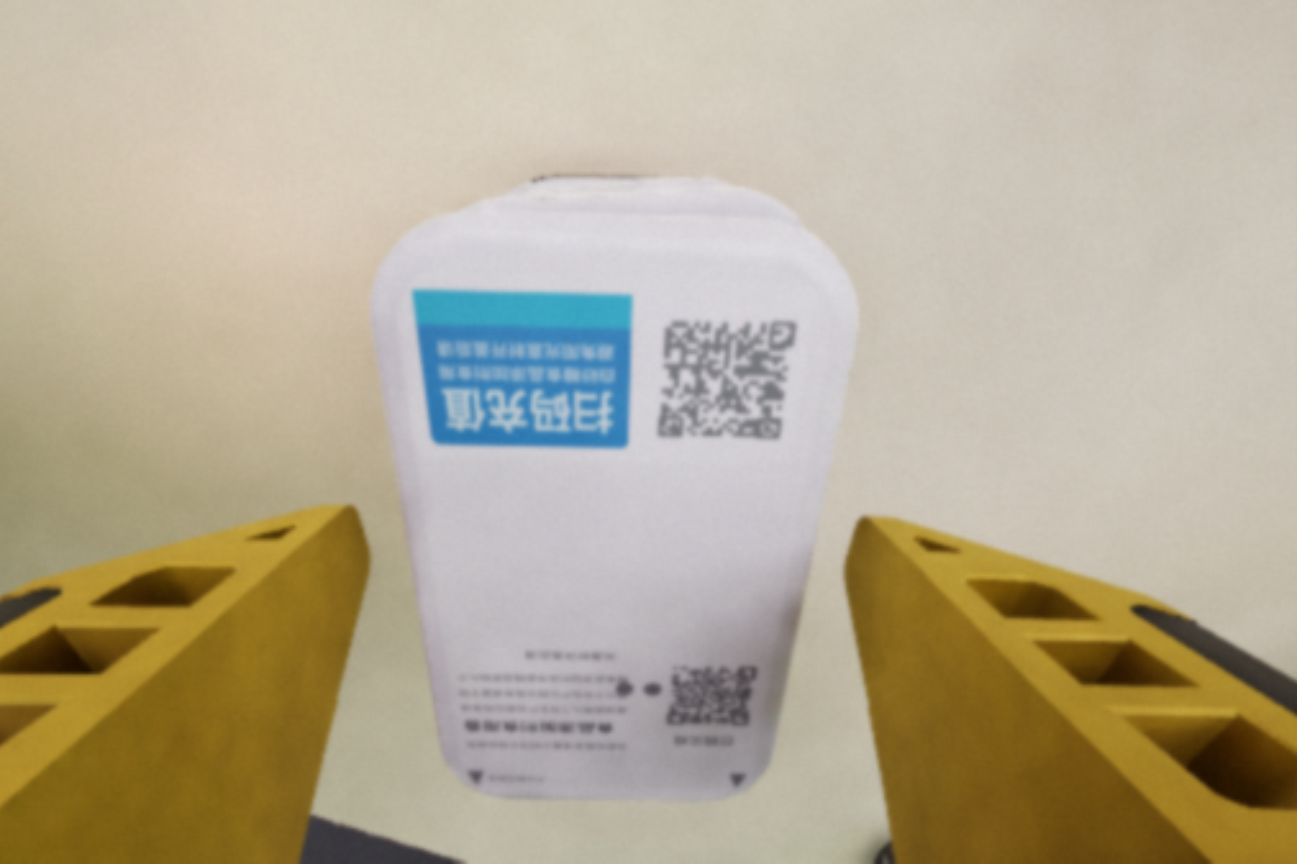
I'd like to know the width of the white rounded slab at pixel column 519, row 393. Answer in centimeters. The estimated width of the white rounded slab at pixel column 519, row 393 is 5.7 cm.
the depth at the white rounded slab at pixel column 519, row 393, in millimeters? The distance from the camera to the white rounded slab at pixel column 519, row 393 is 72 mm.
